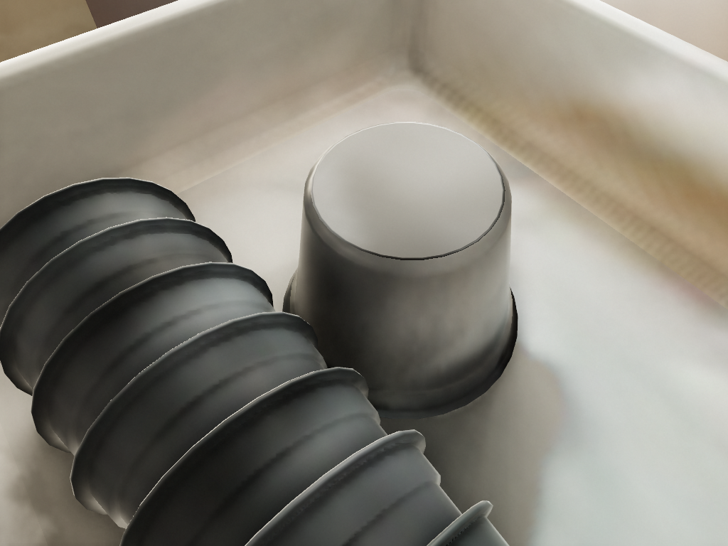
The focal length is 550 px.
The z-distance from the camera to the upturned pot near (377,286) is 4 inches.
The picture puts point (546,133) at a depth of 7 inches.
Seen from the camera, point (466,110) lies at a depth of 8 inches.
